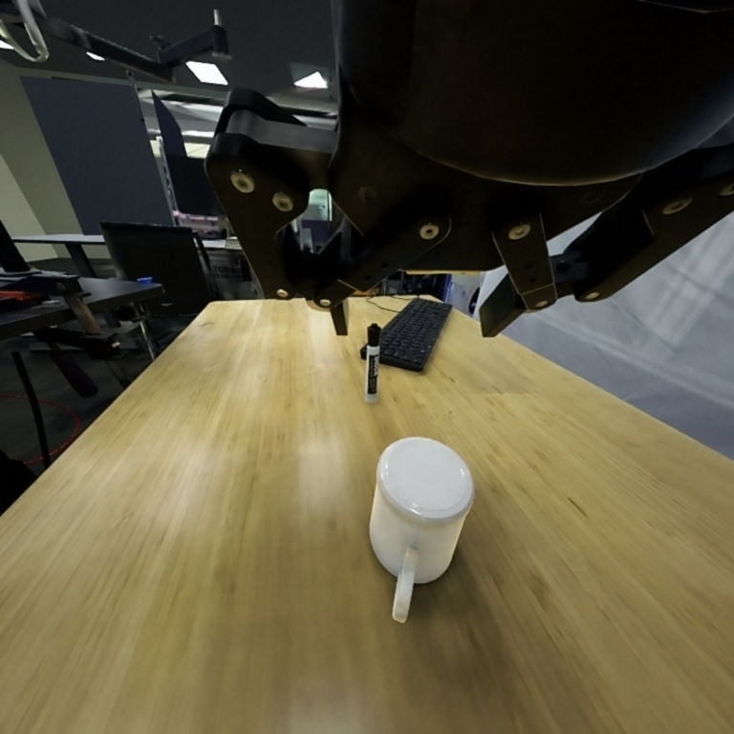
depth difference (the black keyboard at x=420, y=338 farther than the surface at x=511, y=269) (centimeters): 44.2
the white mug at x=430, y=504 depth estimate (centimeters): 15.0
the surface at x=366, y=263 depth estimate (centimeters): 8.3
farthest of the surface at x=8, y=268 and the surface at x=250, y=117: surface at x=8, y=268
